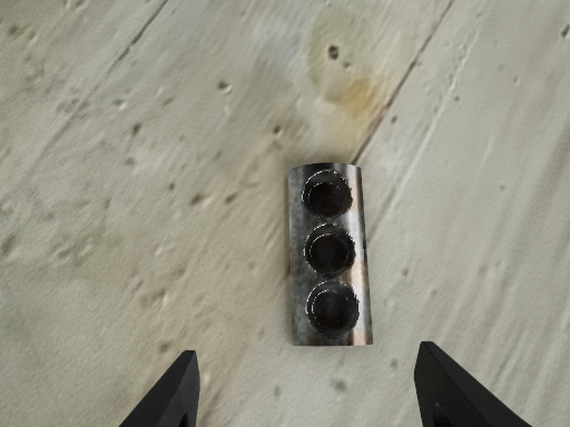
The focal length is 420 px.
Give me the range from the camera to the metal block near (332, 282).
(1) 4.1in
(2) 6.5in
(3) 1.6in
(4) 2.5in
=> 2
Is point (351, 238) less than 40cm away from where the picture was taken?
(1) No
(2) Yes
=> 2
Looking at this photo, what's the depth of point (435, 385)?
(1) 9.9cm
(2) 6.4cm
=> 1
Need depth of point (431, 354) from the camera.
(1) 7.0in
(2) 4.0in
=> 2
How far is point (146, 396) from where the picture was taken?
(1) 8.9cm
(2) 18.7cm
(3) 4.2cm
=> 1
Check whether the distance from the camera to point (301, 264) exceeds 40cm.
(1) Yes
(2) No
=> 2
